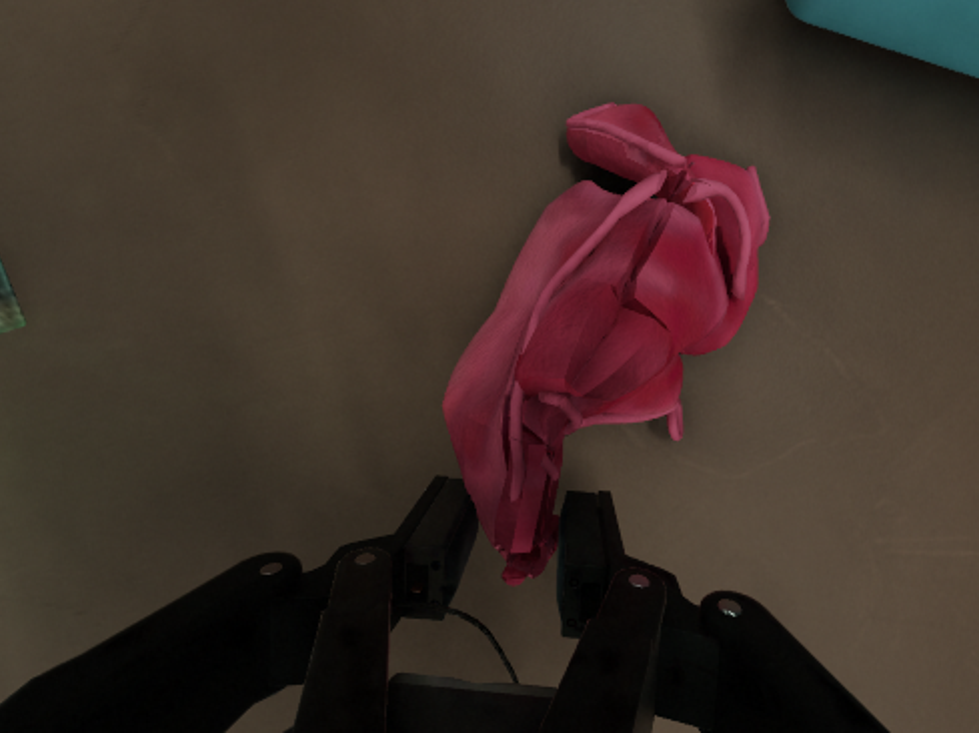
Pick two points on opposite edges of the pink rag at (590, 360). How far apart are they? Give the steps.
Real span ~ 13.9 cm
Edge pixels: (502, 555), (684, 156)
Apparent span = sqrt((684 - 502)**2 + (555 - 156)**2) = 439 px
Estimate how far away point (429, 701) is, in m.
0.075
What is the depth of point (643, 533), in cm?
21.5
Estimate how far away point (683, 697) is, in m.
0.096
